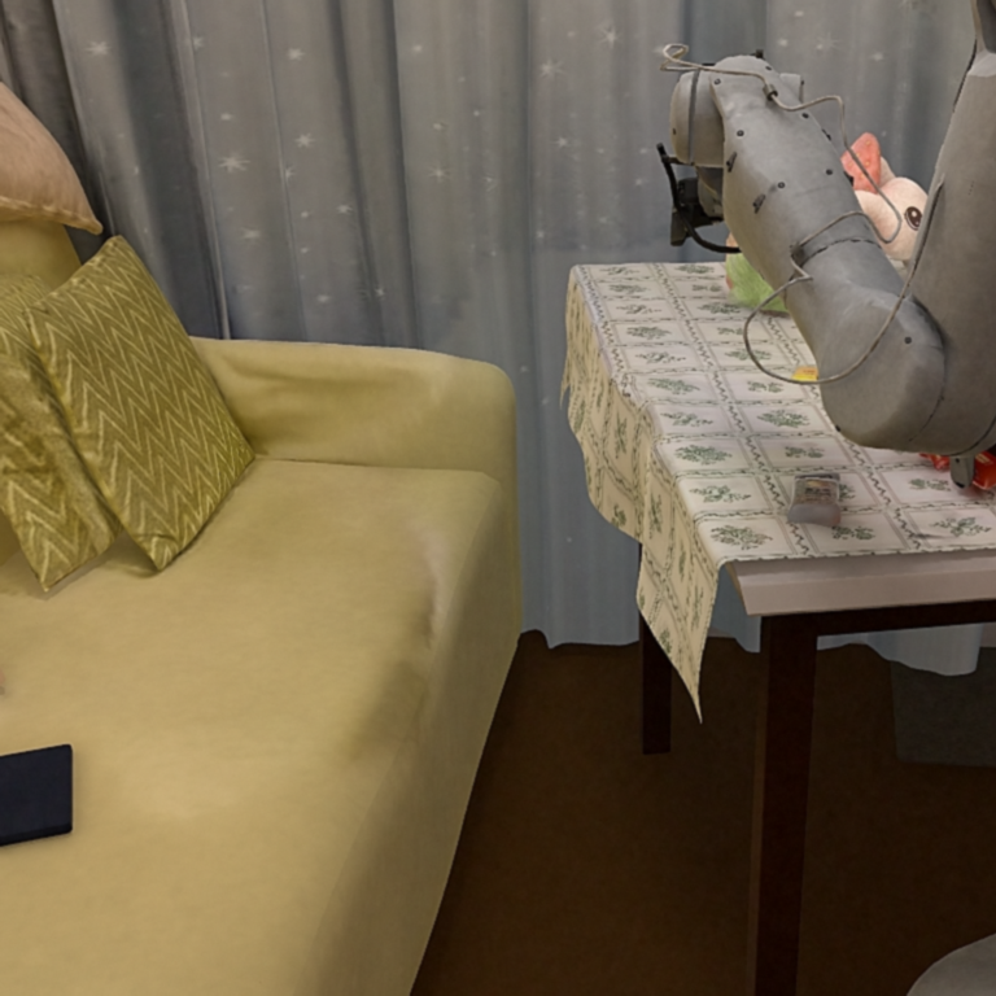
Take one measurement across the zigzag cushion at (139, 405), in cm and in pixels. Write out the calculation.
True size ≈ 35.9 cm
Edge pixels: (68, 280), (205, 521)
Size in pixels = √((205 − 68)² + (521 − 280)²) = 277 px
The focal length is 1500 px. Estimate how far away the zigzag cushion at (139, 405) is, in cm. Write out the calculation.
Distance = focal length × true size / size in pixels = 1500 × 35.9 / 277 = 194.4 cm
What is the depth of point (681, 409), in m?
1.57
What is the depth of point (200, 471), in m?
2.04
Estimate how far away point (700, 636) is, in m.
1.31
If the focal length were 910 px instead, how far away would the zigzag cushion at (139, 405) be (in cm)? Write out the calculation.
Distance = focal length × true size / size in pixels = 910 × 35.9 / 277 = 117.9 cm
